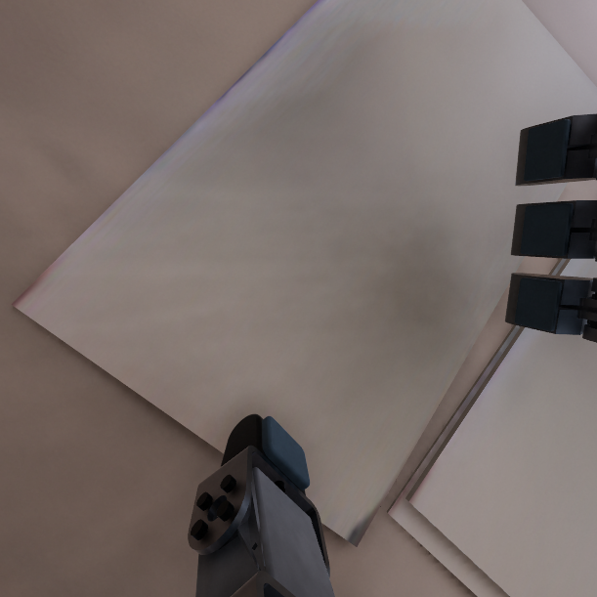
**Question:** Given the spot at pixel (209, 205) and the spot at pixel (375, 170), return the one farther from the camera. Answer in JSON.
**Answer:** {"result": "spot at pixel (375, 170)"}

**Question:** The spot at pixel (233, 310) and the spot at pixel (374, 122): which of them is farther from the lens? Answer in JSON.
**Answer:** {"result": "spot at pixel (374, 122)"}

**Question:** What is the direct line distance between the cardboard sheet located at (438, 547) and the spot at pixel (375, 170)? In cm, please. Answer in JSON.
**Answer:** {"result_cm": 19.2}

